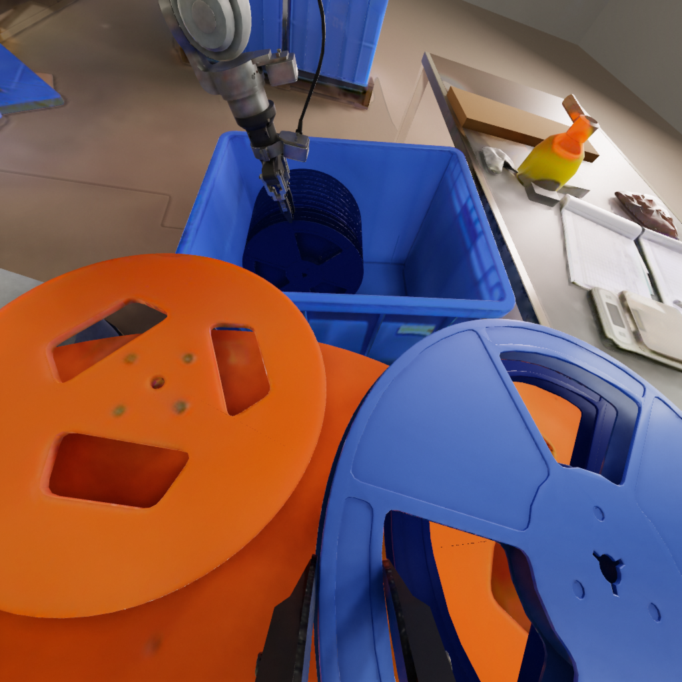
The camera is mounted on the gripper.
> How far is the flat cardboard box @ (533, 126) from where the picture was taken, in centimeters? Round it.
Around 87 centimeters.
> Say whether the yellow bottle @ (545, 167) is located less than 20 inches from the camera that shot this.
no
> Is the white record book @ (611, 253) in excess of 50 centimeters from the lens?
yes
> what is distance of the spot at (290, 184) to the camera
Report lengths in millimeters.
666 millimeters, roughly.
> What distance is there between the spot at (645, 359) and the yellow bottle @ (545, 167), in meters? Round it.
Just about 0.50 meters.
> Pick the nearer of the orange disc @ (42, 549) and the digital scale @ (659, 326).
Should be the orange disc.
